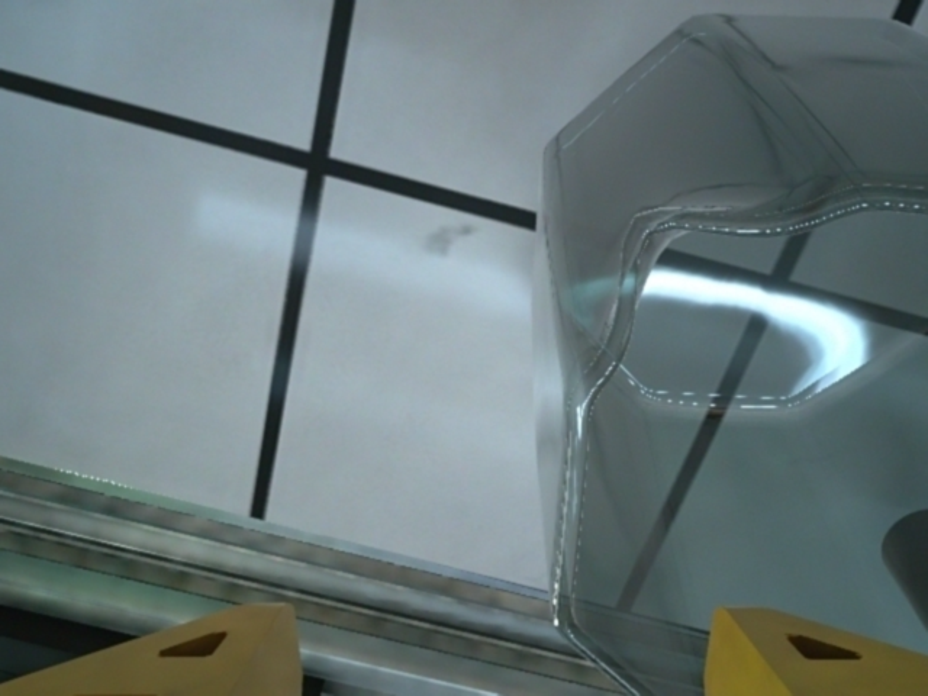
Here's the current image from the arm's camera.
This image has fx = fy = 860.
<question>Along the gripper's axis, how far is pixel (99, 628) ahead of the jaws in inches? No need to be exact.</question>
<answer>Around 5 inches.</answer>
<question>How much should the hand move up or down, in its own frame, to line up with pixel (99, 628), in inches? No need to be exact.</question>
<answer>4 inches down.</answer>
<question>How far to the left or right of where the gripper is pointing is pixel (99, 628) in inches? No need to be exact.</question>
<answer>4 inches left.</answer>
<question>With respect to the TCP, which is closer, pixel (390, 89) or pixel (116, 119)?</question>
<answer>Pixel (390, 89).</answer>
